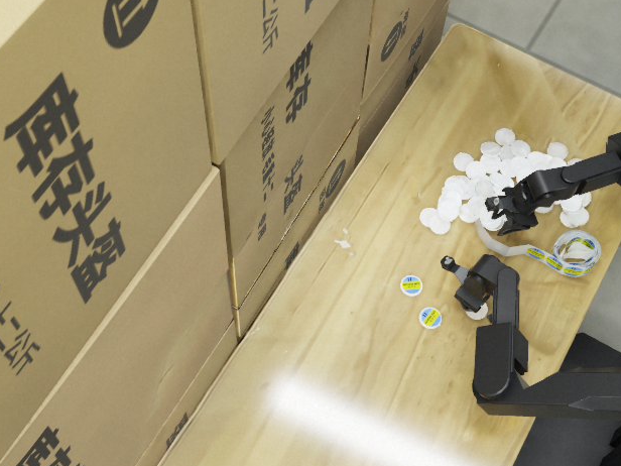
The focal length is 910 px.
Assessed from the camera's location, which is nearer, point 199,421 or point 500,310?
point 500,310

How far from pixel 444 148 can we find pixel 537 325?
0.548 metres

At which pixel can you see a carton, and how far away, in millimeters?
(159, 441), 1968 millimeters

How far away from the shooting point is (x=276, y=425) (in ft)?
6.890

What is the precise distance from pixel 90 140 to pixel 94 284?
279 millimetres

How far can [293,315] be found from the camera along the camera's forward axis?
2.229 m

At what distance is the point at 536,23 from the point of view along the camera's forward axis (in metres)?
3.654

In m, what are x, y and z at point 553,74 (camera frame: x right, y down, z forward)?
(0.695, -0.454, 2.596)

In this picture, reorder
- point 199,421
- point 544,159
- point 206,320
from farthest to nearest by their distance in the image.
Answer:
point 544,159 → point 199,421 → point 206,320

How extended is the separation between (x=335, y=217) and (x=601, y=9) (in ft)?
6.395

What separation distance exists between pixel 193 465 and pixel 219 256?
583 mm

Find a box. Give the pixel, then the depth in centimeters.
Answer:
(84, 422), 149.1 centimeters

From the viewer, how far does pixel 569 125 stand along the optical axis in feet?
8.248

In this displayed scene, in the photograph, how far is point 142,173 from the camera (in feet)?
4.128

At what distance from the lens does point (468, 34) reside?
104.50 inches

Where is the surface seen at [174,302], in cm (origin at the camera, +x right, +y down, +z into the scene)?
(-24.1, 12.3, 161.5)

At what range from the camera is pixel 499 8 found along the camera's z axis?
3.686 meters

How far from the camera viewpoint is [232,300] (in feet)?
6.654

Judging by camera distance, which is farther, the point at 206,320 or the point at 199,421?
the point at 199,421
